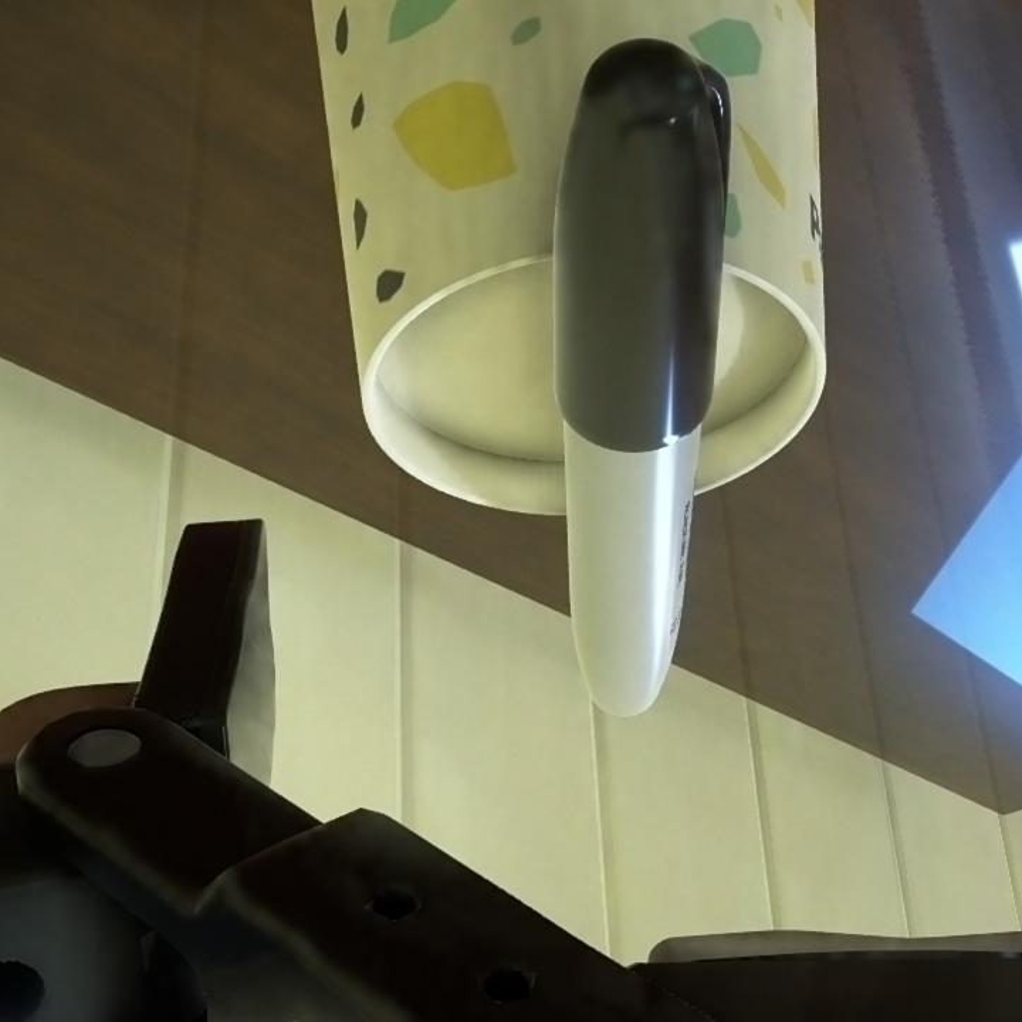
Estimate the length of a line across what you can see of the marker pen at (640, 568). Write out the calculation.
True size ≈ 1.6 cm
Edges: (569, 567), (685, 570)
Size in pixels = √((685 - 569)² + (570 - 567)²) = 116 px
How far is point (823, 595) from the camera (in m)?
0.501
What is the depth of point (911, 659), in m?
0.537
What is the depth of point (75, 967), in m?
0.113
